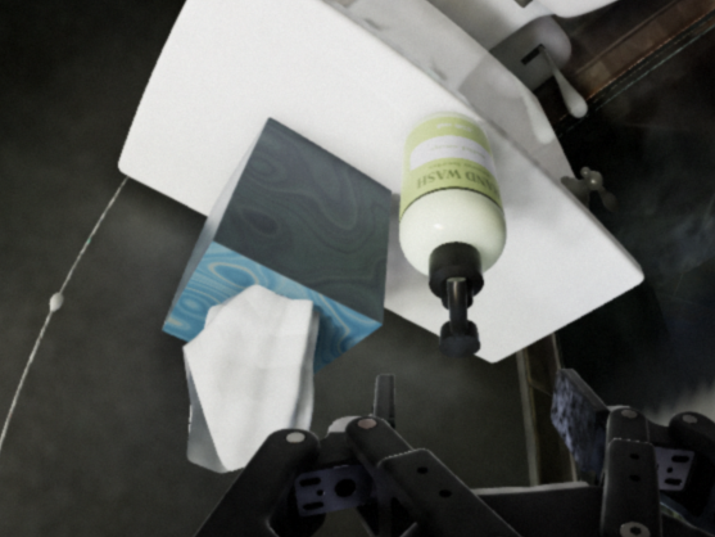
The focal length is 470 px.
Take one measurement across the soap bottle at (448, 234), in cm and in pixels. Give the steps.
Physical size ~ 6.0 cm
Endpoints: (399, 234), (506, 234)
Apparent size = 506 - 399 = 107 px
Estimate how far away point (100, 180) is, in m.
0.340
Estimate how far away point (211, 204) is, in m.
0.369
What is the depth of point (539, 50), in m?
0.798
